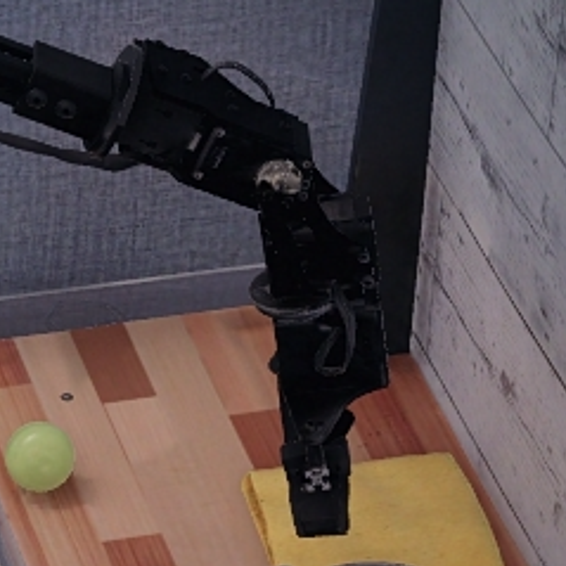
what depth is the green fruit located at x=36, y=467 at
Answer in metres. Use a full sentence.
The image puts the green fruit located at x=36, y=467 at a depth of 2.07 meters.

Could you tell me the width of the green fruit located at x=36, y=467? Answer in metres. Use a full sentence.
A grasp on the green fruit located at x=36, y=467 requires a jaw opening of about 0.03 meters.

